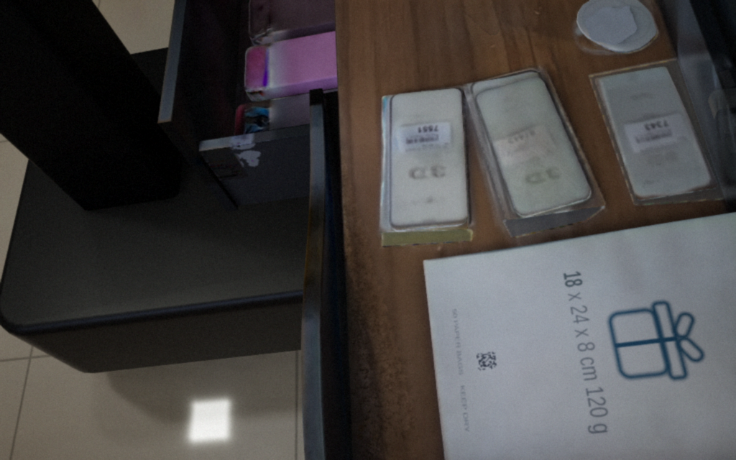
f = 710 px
Would the point at (x=40, y=32) be farther from the viewpoint than the screen protector packet near (x=417, y=176)? Yes or no? yes
How far is the point at (x=123, y=279) from me, looking through this camera? (in millimeters) Number only. 1153
Please give distance of the white disc near (x=610, y=19) from the screen protector packet near (x=417, y=176). (in millimeters) Number only. 244
Of the two, the point at (x=54, y=91) and the point at (x=397, y=162), which one is farther back? point at (x=54, y=91)
For the point at (x=223, y=117) and the point at (x=566, y=146), which is farther from the camera? point at (x=223, y=117)
Tell me the distance from the viewpoint to the white disc near (x=610, y=19). (in millimeters) Number only. 677
